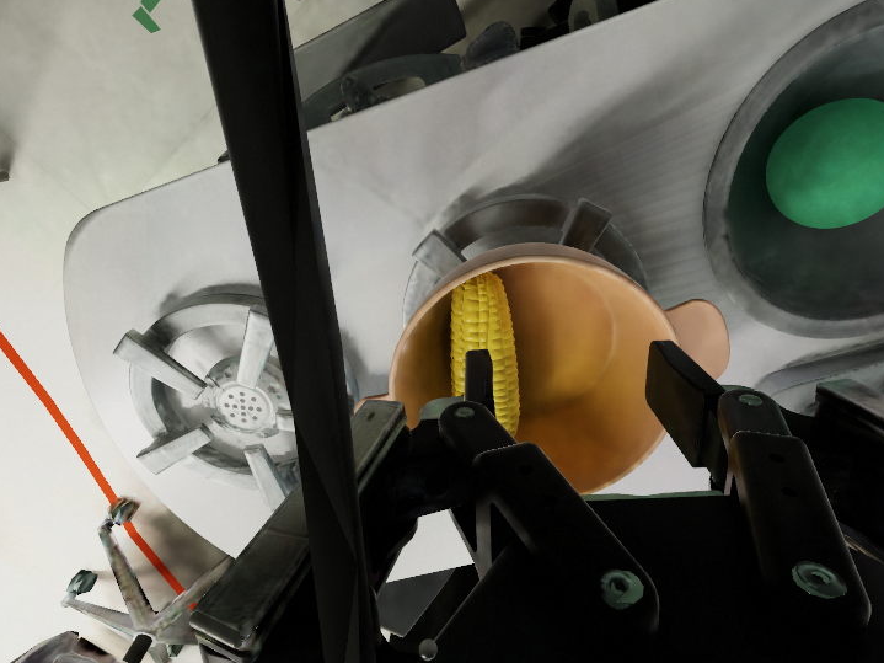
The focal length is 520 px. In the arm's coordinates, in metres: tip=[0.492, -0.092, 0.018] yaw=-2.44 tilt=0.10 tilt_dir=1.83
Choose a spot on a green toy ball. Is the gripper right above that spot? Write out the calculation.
Green toy ball: pixel (846, 151)
Spot straight below the gripper: (540, 280)
Gap right in the image ≈ 0.148 m
Gap up in the image ≈ 0.046 m
Image right, in the arm's axes = (cos(yaw), sin(yaw)) = (cos(-2.44), sin(-2.44)) = (-0.764, -0.645)
Image up, in the arm's axes = (-sin(yaw), cos(yaw)) = (0.645, -0.764)
Move = gap right · image right + gap up · image up = 0.148 · (-0.764, -0.645) + 0.046 · (0.645, -0.764) = (-0.083, -0.131) m
Target = tip + move = (0.492, -0.092) + (-0.083, -0.131) = (0.409, -0.223) m
Length of the move = √((-0.083)² + (-0.131)²) = 0.155 m
Lined up (within 0.02 m)? 0.155 ≥ 0.02, so no
